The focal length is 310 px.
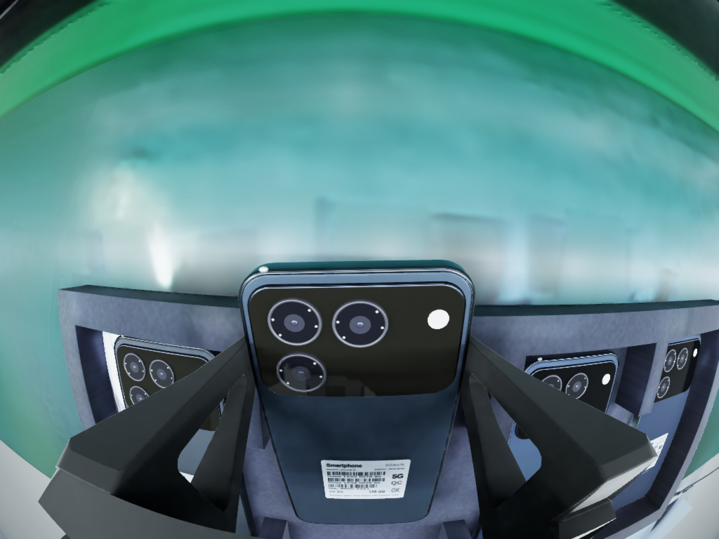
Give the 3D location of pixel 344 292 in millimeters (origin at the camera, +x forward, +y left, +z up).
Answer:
(94, 5, -7)

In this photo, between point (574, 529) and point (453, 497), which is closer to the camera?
point (574, 529)

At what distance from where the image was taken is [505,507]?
2.54 inches

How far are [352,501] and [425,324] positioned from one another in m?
0.112

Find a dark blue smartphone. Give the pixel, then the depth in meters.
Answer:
[361,430], 0.114 meters

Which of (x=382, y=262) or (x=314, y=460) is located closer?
(x=382, y=262)

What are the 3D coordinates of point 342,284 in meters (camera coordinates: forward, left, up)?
(0.094, 0.005, -0.005)

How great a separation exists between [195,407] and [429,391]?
0.258 feet

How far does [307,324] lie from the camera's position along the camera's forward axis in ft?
0.316

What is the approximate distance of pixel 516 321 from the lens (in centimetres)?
12.0

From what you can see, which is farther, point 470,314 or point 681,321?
point 681,321

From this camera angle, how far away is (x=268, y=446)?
150mm

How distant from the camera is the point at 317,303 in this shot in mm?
95

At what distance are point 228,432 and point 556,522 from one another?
0.098 metres

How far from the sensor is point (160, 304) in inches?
4.75

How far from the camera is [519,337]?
0.120 m

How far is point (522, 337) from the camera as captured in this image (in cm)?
12.0

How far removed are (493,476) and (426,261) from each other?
7.5 centimetres
